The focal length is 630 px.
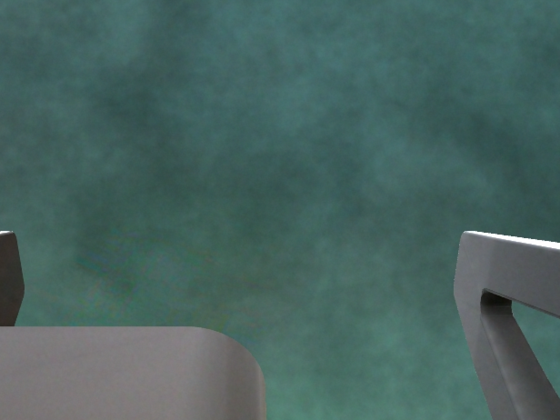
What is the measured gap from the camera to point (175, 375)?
42mm

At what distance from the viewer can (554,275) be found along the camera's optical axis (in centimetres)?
9.2

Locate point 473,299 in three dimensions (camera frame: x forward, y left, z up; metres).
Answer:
(0.122, -0.037, -0.017)

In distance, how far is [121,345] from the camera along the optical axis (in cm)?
4.6

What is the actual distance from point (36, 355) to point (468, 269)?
3.76 inches

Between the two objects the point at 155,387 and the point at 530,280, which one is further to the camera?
the point at 530,280

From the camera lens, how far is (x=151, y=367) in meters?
0.04

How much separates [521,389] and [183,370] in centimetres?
8.2

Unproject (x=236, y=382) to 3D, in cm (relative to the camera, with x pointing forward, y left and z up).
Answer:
(4.4, 0.3, -1.2)

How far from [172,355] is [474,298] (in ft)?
0.29

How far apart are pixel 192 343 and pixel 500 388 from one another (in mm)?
81

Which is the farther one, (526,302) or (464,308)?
(464,308)

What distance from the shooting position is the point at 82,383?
0.139 feet

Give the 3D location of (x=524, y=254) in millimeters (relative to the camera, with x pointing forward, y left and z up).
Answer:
(100, -38, -7)

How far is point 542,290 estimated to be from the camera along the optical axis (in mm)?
95

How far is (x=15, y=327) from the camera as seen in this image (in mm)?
47

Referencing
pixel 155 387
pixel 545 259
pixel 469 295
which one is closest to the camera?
pixel 155 387

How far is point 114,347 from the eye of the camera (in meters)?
0.05

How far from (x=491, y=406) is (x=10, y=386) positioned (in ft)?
0.30

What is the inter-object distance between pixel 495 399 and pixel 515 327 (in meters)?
0.01

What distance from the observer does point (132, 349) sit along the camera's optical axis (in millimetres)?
46

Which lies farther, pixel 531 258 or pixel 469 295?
pixel 469 295

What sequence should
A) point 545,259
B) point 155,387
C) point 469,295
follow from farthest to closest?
point 469,295 > point 545,259 > point 155,387
